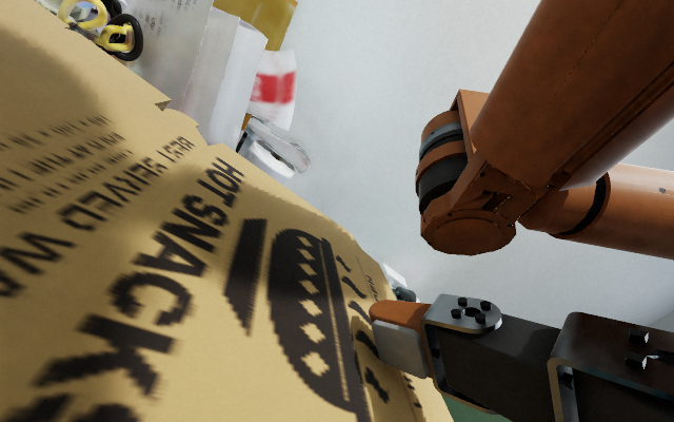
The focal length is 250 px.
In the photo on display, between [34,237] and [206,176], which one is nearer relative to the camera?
[34,237]

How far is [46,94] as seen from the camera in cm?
9.7

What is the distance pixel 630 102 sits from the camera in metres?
0.094

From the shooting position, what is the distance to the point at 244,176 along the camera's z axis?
16.7 cm

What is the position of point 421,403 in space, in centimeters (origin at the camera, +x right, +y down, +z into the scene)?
(4.2, 9.4, 12.2)

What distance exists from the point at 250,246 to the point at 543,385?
0.116 metres

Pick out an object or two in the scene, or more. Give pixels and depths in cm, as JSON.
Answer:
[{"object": "scissors", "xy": [108, 31], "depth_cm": 27.4}, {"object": "translucent plastic packaging", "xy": [268, 136], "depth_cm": 50.0}]

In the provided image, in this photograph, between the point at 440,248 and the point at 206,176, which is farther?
the point at 440,248

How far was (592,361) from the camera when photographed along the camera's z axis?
6.3cm

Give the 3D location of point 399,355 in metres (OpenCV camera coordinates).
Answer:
(0.028, 0.064, 0.111)

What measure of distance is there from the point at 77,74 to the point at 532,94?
0.213 meters

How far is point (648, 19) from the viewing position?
79 mm

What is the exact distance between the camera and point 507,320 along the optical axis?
0.304ft

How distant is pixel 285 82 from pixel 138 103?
285 mm

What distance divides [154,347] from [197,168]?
9.7 centimetres

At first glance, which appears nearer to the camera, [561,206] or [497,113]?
[497,113]

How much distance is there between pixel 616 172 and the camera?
0.699ft

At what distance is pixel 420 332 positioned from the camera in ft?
0.340
